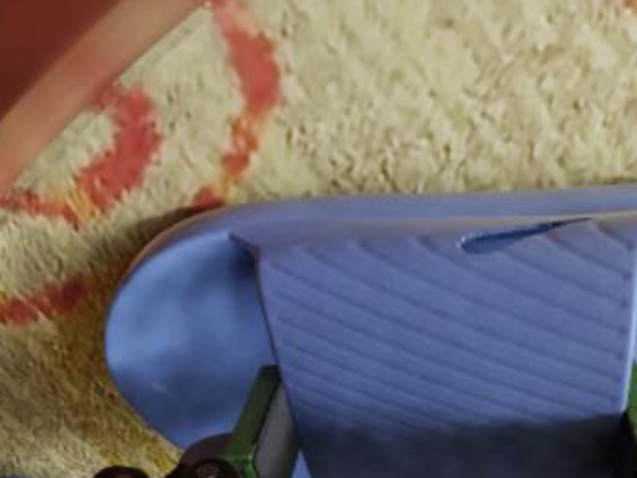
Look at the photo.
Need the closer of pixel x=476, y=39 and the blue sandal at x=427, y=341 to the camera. The blue sandal at x=427, y=341
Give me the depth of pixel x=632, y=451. 10.2 centimeters
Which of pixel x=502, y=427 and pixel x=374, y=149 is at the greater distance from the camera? Pixel x=374, y=149
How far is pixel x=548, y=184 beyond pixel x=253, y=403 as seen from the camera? 6.2 centimeters
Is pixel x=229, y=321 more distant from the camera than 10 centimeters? Yep
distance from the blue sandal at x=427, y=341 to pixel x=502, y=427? 2.7 centimeters
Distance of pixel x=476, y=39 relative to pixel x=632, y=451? 13.5 centimeters
